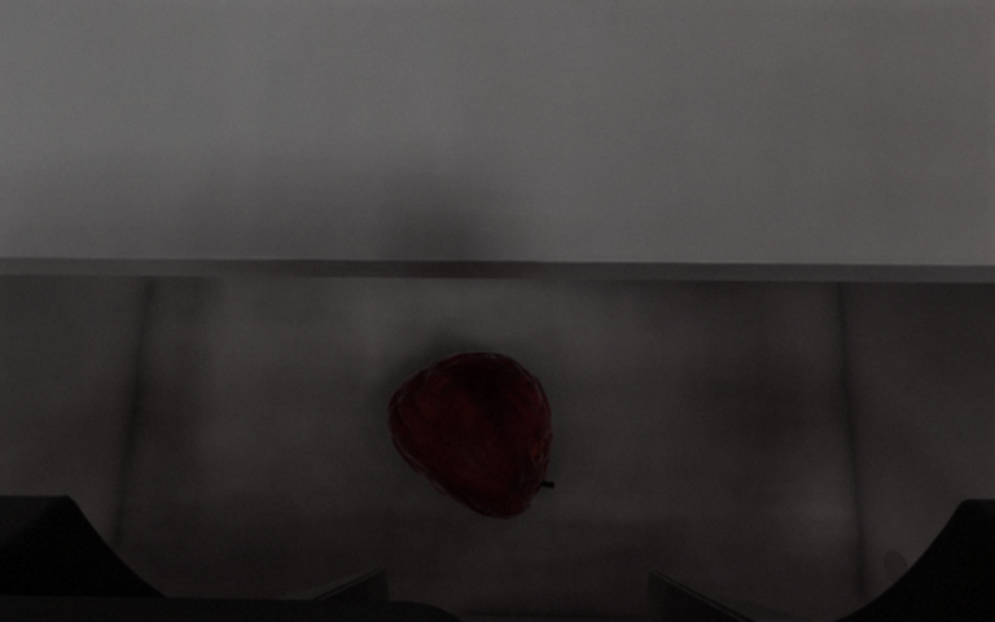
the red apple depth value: 8 inches
